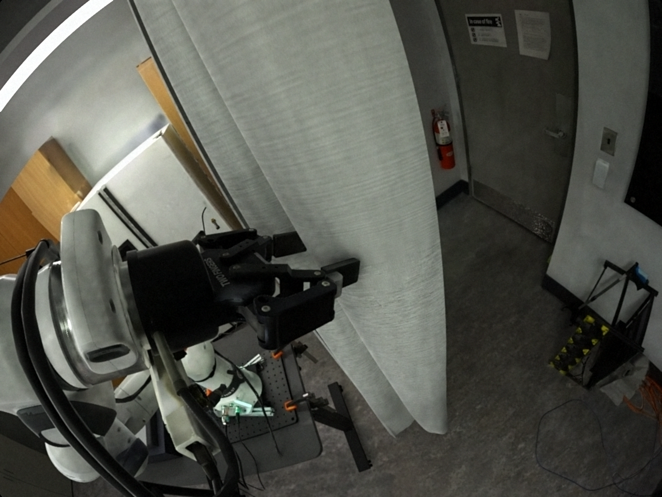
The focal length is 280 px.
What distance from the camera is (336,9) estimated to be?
106 mm

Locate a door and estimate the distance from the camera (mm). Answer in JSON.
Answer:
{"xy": [535, 102], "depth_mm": 1229}

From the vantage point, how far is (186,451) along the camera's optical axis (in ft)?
0.457

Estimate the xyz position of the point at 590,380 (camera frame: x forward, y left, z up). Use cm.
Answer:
(103.3, -151.2, -77.0)

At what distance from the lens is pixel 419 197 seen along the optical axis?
19.6cm

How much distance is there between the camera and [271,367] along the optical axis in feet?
3.082

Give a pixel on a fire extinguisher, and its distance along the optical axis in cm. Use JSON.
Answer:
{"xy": [439, 115], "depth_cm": 182.5}

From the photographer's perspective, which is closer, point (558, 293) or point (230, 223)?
point (558, 293)

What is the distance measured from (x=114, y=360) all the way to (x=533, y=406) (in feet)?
6.129

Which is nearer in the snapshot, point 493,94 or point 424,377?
point 424,377

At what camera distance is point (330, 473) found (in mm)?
1364

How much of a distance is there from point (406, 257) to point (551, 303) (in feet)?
6.390

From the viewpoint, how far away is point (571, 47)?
0.789 meters

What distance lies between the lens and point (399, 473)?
1.236 m

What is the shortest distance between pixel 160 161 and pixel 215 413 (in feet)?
4.597

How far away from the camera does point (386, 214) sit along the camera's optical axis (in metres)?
0.202

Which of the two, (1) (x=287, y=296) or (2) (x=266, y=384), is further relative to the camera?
(2) (x=266, y=384)

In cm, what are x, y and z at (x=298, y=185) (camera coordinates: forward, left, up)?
(18.8, 2.2, 4.3)

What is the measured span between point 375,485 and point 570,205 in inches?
73.44
